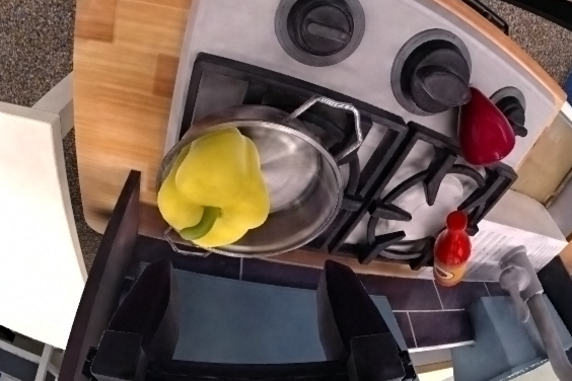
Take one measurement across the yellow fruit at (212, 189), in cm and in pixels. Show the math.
True size ≈ 4.7 cm
Edges: (158, 203), (262, 177)
Size in pixels = sqrt((262 - 158)^2 + (203 - 177)^2) = 107 px
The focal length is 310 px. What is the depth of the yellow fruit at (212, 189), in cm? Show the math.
Depth = focal length * true size / size in pixels = 310 * 4.7 / 107 = 13.6 cm
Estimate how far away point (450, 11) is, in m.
0.142
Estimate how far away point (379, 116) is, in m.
0.170
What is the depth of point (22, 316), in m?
0.589
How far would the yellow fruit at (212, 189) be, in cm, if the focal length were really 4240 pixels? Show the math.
Depth = focal length * true size / size in pixels = 4240 * 4.7 / 107 = 186.2 cm
